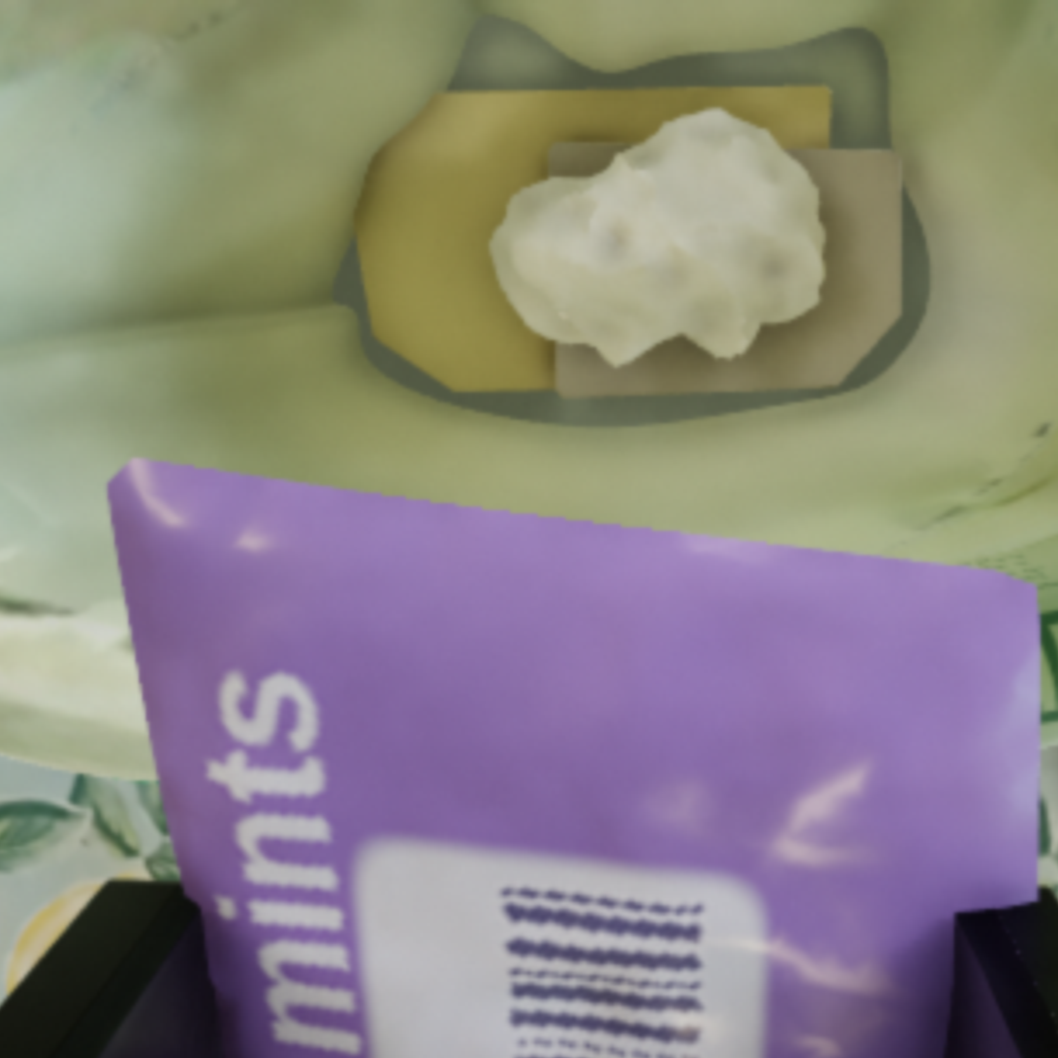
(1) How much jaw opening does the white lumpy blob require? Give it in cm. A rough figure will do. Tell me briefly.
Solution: Best guess: 6 cm.
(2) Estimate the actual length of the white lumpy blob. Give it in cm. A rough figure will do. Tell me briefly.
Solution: Around 8 cm, longest side.
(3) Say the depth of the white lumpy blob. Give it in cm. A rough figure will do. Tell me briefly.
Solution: Roughly 30 cm from the viewpoint.
